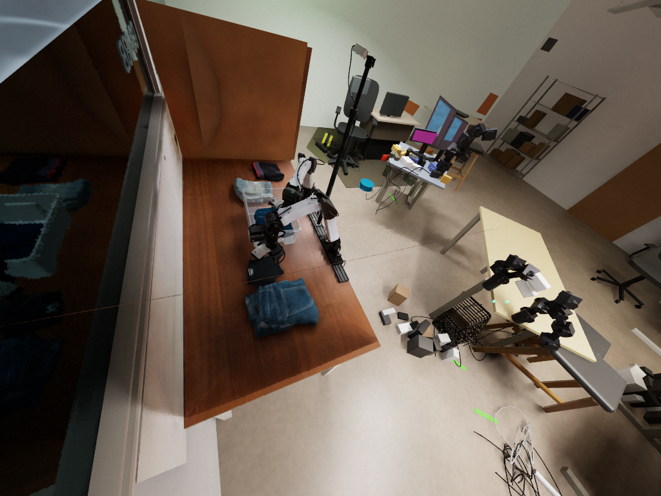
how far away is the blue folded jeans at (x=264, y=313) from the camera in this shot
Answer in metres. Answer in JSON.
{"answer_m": 0.95}
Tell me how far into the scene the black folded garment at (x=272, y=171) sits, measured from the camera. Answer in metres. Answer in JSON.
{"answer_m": 1.68}
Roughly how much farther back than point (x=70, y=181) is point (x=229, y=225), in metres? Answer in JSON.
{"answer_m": 0.84}
